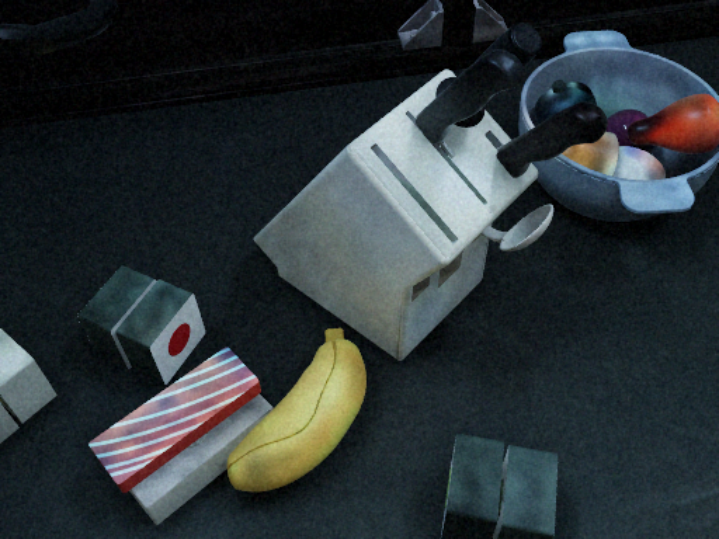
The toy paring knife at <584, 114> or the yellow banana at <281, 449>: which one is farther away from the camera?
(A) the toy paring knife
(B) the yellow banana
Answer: B
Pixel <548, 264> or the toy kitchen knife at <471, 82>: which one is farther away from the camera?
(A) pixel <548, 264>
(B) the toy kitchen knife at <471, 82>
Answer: A
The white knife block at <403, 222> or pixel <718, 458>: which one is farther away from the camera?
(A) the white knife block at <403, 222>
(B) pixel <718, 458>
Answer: B
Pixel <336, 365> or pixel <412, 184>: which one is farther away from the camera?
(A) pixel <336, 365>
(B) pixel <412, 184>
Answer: A
